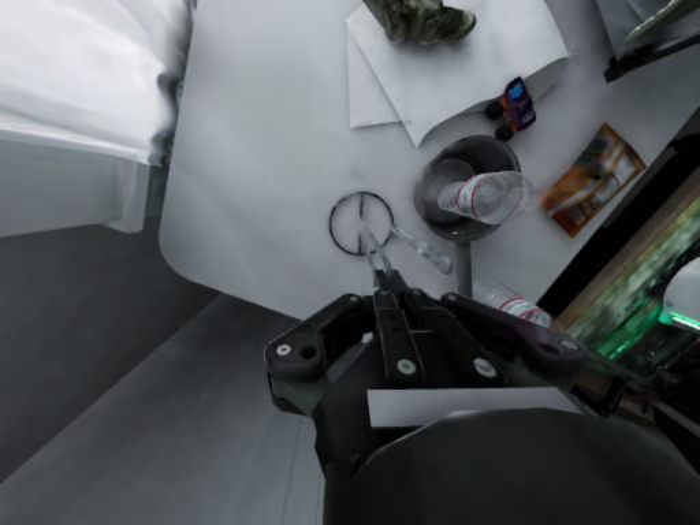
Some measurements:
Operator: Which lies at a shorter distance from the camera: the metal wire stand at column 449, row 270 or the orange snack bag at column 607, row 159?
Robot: metal wire stand
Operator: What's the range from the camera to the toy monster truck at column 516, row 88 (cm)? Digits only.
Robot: 31.2
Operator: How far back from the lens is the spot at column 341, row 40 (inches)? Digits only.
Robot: 12.7
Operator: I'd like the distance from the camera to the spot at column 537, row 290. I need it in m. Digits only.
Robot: 0.476
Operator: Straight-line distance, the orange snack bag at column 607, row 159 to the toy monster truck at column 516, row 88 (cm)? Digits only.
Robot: 21.2
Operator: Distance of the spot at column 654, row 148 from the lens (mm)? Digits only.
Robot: 384
